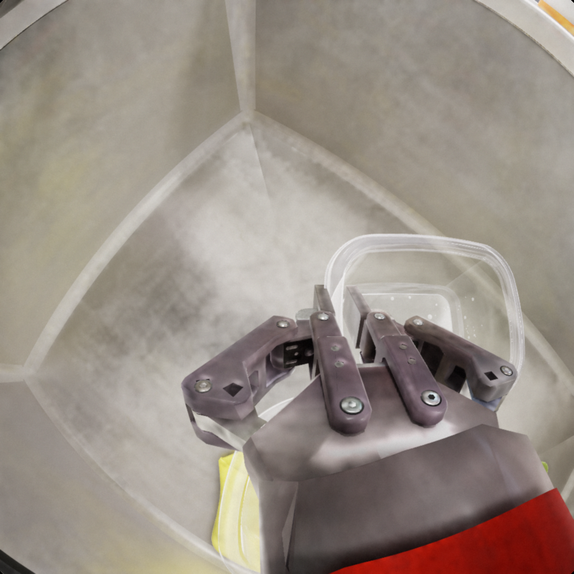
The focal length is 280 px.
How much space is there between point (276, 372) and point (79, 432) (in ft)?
0.776

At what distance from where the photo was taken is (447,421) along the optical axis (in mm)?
69

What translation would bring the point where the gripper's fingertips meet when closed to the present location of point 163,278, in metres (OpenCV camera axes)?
(-0.142, -0.015, 0.068)

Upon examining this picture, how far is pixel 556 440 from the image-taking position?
210mm

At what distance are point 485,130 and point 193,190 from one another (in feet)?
0.859

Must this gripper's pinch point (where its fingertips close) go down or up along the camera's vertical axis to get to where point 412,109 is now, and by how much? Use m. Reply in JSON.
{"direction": "up", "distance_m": 0.140}

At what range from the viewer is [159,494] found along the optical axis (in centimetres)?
19.0

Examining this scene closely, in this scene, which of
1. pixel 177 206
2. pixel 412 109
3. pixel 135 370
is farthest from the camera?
pixel 177 206

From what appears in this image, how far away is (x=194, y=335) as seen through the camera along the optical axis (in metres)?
0.231

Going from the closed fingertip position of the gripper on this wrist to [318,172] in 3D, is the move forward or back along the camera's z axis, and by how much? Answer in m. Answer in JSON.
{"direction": "forward", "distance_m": 0.099}

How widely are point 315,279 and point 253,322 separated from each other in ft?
0.220

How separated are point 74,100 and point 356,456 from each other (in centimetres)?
23.6

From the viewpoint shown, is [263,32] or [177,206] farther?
[177,206]

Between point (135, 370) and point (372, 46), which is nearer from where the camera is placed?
point (372, 46)

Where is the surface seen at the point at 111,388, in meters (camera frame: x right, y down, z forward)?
(-0.164, 0.095, 0.213)

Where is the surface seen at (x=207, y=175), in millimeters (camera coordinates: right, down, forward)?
(-82, -114, 263)

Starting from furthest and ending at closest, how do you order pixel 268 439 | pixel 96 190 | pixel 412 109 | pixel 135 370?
1. pixel 135 370
2. pixel 96 190
3. pixel 412 109
4. pixel 268 439

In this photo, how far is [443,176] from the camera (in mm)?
195

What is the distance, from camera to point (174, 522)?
0.591ft

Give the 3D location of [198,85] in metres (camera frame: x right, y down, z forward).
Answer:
(-0.080, -0.182, 0.197)

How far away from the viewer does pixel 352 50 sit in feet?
0.489

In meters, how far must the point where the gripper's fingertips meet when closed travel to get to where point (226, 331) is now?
0.108

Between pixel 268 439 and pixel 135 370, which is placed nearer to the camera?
pixel 268 439

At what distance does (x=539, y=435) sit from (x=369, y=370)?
0.354 metres

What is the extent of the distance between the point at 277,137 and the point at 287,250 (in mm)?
135

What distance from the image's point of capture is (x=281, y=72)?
0.205 metres

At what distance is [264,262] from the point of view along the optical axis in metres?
0.250
